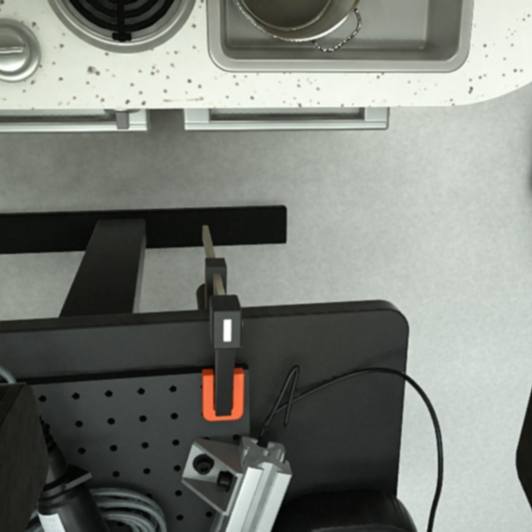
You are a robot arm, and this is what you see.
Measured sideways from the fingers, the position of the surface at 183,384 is 3.2 inches left.
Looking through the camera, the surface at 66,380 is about 19.7 inches away.
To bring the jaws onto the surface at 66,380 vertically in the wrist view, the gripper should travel 9.6 inches down.
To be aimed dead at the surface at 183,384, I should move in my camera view down.
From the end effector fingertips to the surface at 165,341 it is 15.9 inches.
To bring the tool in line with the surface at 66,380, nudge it left.
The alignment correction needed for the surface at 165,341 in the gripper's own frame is 3.8 inches left and 8.8 inches down.
